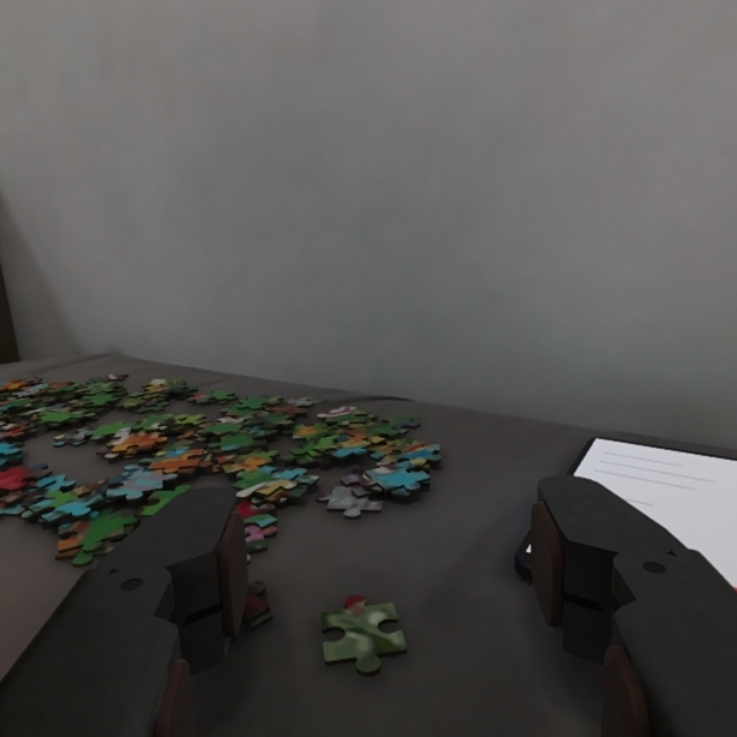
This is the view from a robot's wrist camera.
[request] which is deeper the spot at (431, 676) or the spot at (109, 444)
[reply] The spot at (109, 444) is the farther one.
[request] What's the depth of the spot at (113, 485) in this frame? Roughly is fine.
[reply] Roughly 30 cm.
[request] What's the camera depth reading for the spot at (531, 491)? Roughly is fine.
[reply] About 29 cm.
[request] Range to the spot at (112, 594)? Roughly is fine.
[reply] I'd estimate 13 cm.
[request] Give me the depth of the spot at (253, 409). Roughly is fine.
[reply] Depth: 42 cm.
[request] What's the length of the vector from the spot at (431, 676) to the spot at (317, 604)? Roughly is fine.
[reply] Around 5 cm.
